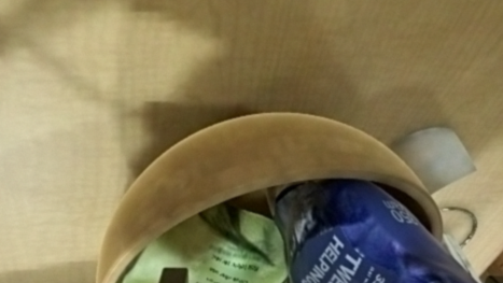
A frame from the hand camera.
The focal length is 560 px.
<question>How far in the gripper's pointing direction does the wooden bowl at (186,185) lie beyond the fingertips? Reply in plain English.</question>
<answer>17.6 cm or so.</answer>
<question>I need to center on the wooden bowl at (186,185). Shift left or right? Reply in plain English.</question>
<answer>Left, no doubt.</answer>
<question>Tell me the horizontal and vertical moves to align the end effector with the spot at pixel (363,0). Reply in plain English.</question>
<answer>Translate 6.4 cm to the right and 9.4 cm up.</answer>
<question>fingertips to the spot at pixel (363,0), forward component along the gripper's pointing direction only? Reply in plain English.</question>
<answer>Estimated 27.1 cm.</answer>
